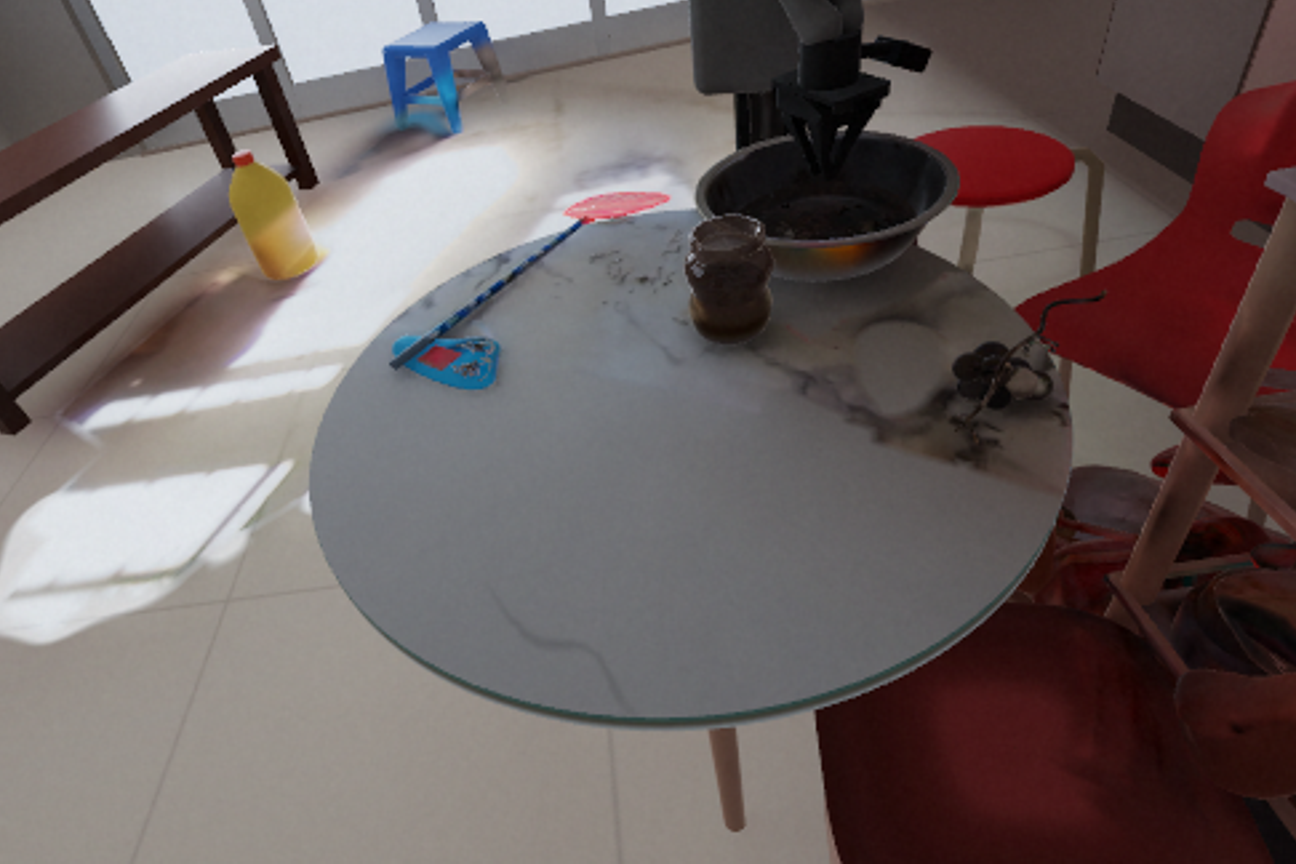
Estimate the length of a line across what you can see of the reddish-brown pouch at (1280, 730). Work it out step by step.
Physical size ~ 8.2 cm
Edge pixels: (1279, 797), (1282, 675)
Size in pixels = sqrt((1282 - 1279)**2 + (797 - 675)**2) = 122 px
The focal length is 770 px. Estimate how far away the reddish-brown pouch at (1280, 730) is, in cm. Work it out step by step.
Distance from the camera = focal length * physical size / size in pixels = 770 * 8.2 / 122 = 51.8 cm
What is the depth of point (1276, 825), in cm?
67.3
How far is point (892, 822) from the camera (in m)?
0.56
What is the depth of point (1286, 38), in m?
1.27
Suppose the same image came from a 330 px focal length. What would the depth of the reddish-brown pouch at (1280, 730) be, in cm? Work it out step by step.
Distance from the camera = focal length * physical size / size in pixels = 330 * 8.2 / 122 = 22.2 cm
